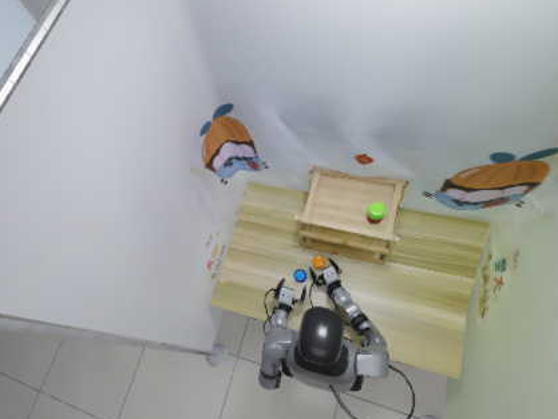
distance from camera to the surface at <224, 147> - 1.326 m
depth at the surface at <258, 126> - 1.214 m
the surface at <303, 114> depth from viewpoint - 1.113 m
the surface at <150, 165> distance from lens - 0.890 m
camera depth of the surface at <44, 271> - 0.607 m
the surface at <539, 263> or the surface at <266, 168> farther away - the surface at <266, 168>
